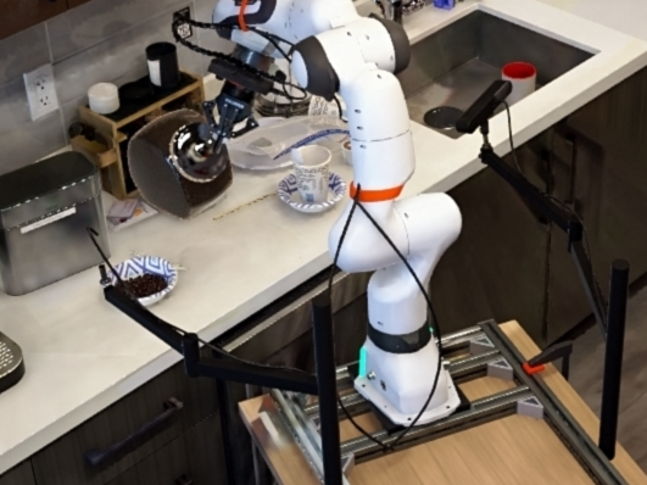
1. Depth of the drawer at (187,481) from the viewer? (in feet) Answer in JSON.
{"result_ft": 10.6}
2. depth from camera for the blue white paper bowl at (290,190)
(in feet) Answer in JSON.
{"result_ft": 11.3}
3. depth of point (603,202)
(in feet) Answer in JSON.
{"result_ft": 13.4}
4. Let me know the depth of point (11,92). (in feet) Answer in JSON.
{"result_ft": 10.9}
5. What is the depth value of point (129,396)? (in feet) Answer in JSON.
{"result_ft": 9.9}
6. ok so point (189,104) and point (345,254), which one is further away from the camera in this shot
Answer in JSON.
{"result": "point (189,104)"}
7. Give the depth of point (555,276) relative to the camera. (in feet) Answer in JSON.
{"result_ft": 13.3}
